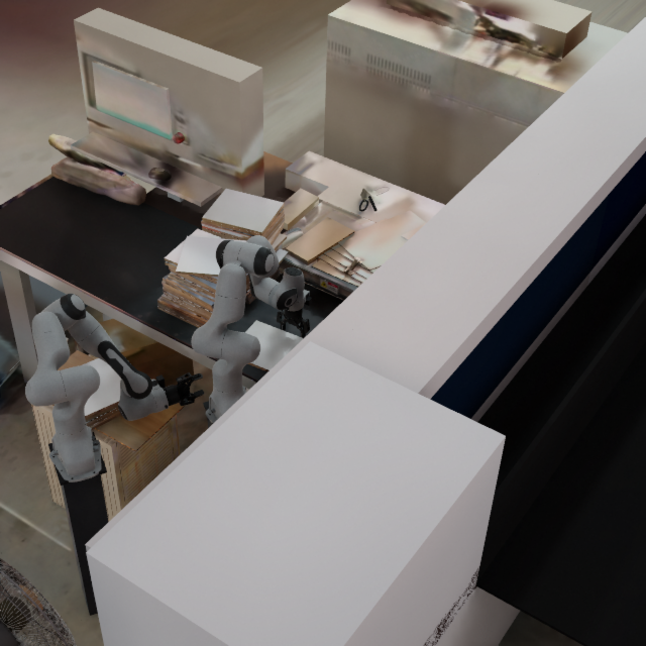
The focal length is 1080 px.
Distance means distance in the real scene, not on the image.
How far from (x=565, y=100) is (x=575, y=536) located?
189.6cm

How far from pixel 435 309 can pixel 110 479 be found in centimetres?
176.3

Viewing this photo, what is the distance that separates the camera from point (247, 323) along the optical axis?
4562mm

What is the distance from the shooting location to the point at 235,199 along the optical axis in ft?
15.36

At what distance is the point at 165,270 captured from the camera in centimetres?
482.0

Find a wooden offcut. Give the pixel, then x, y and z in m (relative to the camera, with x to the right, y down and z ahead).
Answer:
(327, 227), at (0.020, -0.429, 4.864)

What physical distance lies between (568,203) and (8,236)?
8.358 feet

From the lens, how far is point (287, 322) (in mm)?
4573

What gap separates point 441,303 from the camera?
3572 mm

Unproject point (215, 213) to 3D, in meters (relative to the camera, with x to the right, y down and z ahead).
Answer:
(-0.458, -0.466, 4.600)

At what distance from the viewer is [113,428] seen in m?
4.45

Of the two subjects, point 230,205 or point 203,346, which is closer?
point 203,346

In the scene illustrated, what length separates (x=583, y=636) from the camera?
3.46 m

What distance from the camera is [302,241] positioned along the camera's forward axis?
15.674 ft

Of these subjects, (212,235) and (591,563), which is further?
(212,235)

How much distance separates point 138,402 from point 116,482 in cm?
57.9

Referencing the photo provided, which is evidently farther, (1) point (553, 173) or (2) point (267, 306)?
(2) point (267, 306)

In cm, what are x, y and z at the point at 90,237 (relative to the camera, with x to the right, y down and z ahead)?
(-107.3, -39.3, 498.6)
